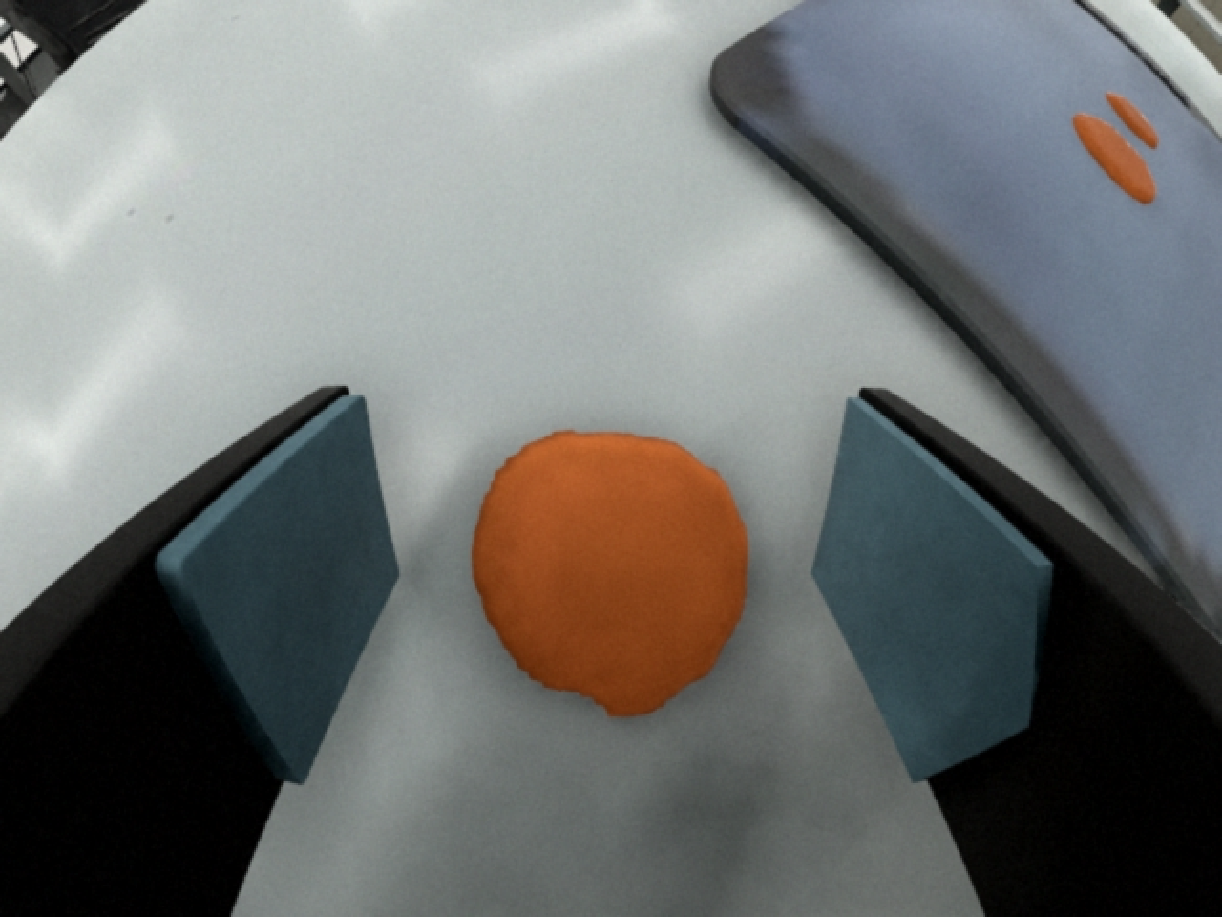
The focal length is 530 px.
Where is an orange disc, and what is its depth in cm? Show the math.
Location: (613, 591)
Edges: (482, 504), (736, 624)
Size in the image = √((736 - 482)² + (624 - 504)²) = 281 px
Actual size ≈ 4.4 cm
Depth = focal length × actual size / size in the image = 530 × 4.4 / 281 = 8.3 cm
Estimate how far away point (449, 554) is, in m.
0.084
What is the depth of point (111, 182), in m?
0.109
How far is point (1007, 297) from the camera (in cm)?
9.0
